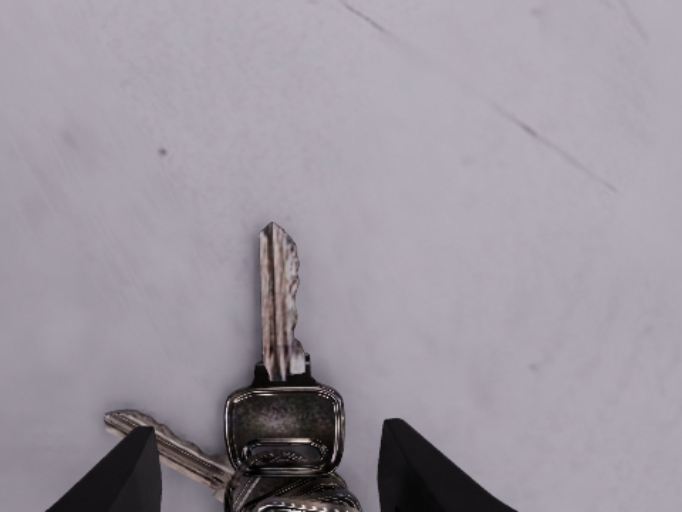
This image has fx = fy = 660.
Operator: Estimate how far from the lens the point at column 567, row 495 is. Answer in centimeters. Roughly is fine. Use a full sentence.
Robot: Looking through the camera, the point at column 567, row 495 is about 15 centimeters away.
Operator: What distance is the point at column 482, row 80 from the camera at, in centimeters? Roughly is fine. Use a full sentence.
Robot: In this image, the depth of the point at column 482, row 80 is roughly 13 centimeters.
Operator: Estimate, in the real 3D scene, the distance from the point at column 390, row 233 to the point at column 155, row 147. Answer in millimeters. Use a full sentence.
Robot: The vector from the point at column 390, row 233 to the point at column 155, row 147 has a length of 50 millimeters.
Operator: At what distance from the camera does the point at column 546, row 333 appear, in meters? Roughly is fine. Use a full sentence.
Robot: The point at column 546, row 333 is at a depth of 0.14 meters.
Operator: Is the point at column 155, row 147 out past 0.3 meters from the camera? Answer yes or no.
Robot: no
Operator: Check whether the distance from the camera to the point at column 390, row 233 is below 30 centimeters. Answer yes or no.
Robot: yes
